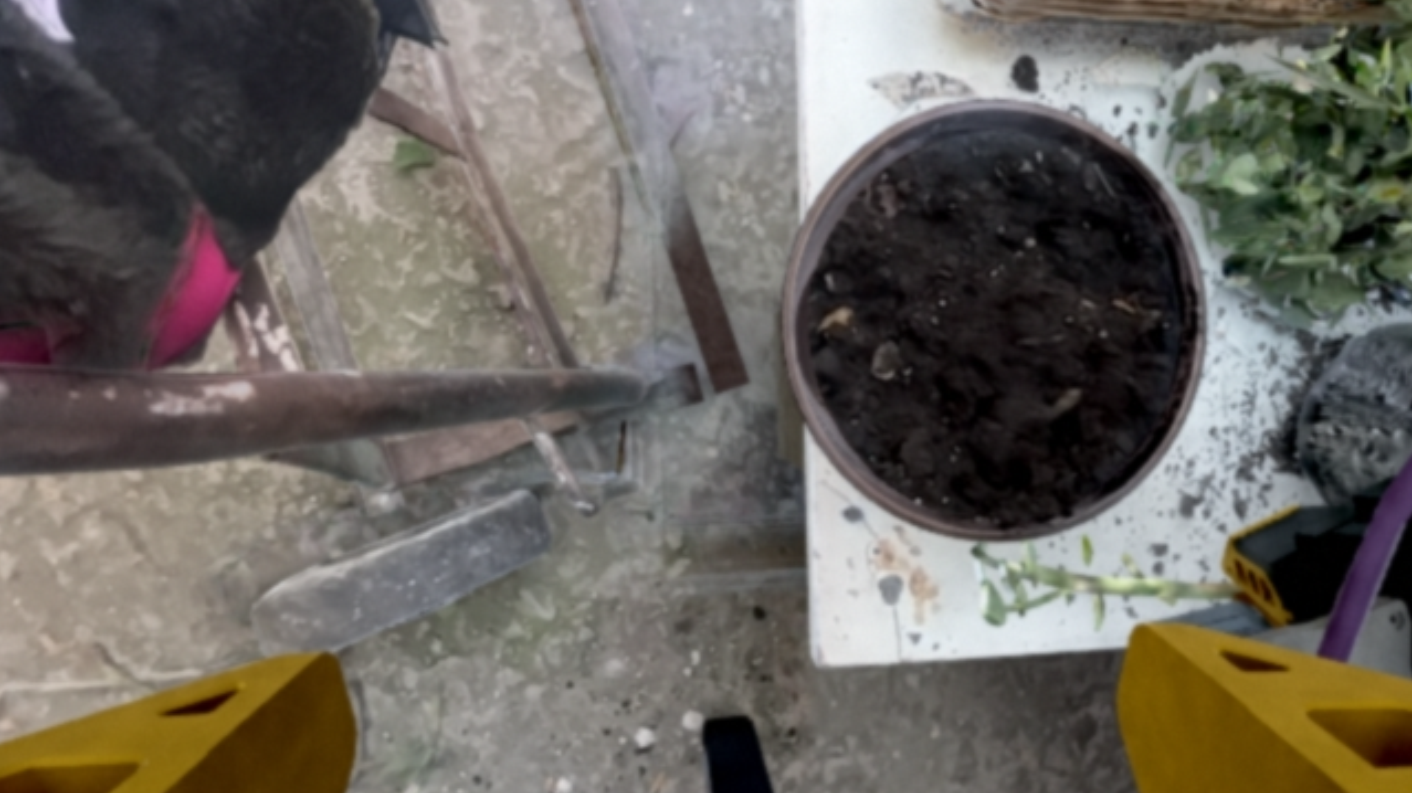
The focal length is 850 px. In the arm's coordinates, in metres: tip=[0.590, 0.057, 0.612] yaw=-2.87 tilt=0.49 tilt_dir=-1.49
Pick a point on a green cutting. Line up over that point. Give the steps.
Green cutting: pixel (991, 606)
Where the gripper would land: (666, 412)
Error right in the picture: about 0.124 m
Error up in the picture: about -0.065 m
Picture right, in the arm's axes = (cos(yaw), sin(yaw)) = (cos(-2.87), sin(-2.87)) = (-0.963, -0.268)
Picture up, in the arm's axes = (-sin(yaw), cos(yaw)) = (0.268, -0.963)
Move = error right * picture right + error up * picture up = 0.124 * (-0.963, -0.268) + (-0.065) * (0.268, -0.963) = (-0.137, 0.029) m
Target = tip + move = (0.590, 0.057) + (-0.137, 0.029) = (0.453, 0.086) m
Distance to move = sqrt((-0.137)^2 + 0.029^2) = 0.140 m
Lined up before the move (within 0.02 m)? 0.140 >= 0.02, so no
